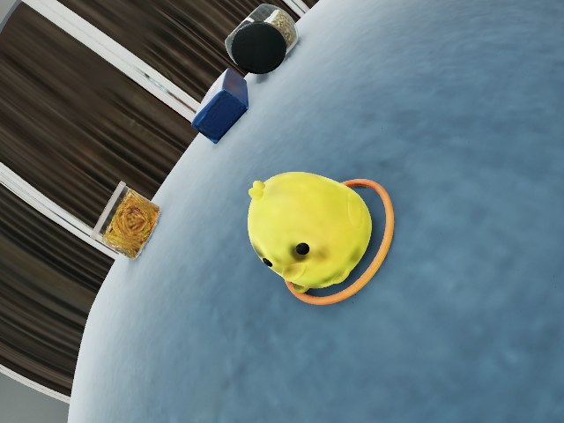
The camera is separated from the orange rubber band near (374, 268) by 7 centimeters.
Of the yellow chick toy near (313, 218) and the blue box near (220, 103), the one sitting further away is the blue box.
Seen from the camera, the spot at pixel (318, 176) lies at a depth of 8 centimeters.
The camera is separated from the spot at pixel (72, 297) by 64 centimeters.
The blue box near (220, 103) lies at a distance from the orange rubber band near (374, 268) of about 25 centimeters.
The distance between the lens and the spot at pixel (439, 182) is 7 centimeters.
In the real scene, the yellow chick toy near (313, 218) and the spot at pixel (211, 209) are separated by 14 centimeters, point to point.
